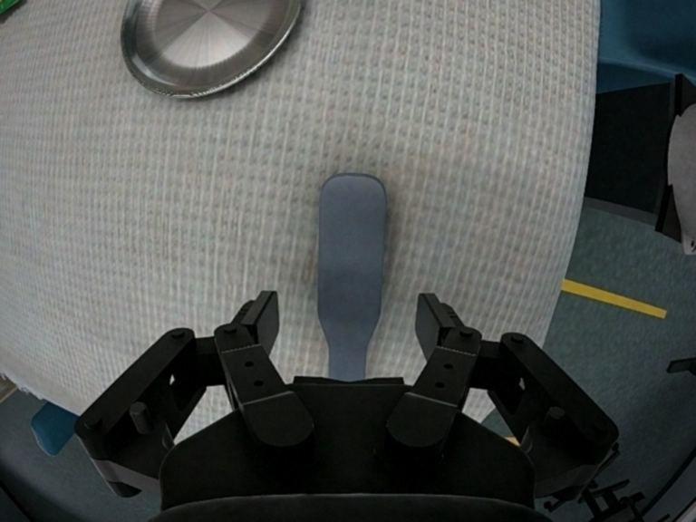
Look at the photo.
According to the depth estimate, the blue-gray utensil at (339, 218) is 18.4 centimeters from the camera.
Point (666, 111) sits 18.8 centimeters from the camera.
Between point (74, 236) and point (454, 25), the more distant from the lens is point (74, 236).
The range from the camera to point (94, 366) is 25.7 centimeters.
